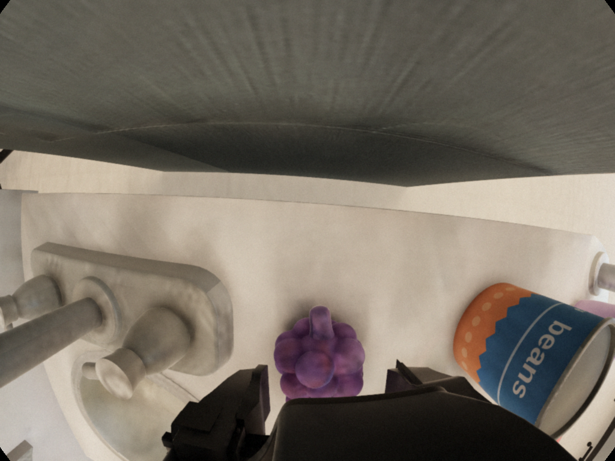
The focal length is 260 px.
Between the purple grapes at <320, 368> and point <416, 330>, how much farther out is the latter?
0.039 m.
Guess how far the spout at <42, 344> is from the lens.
0.058 m.
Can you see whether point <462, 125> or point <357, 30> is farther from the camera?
Point <462, 125>.
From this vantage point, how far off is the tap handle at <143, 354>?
0.077 m.
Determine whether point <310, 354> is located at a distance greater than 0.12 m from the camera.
Nope.
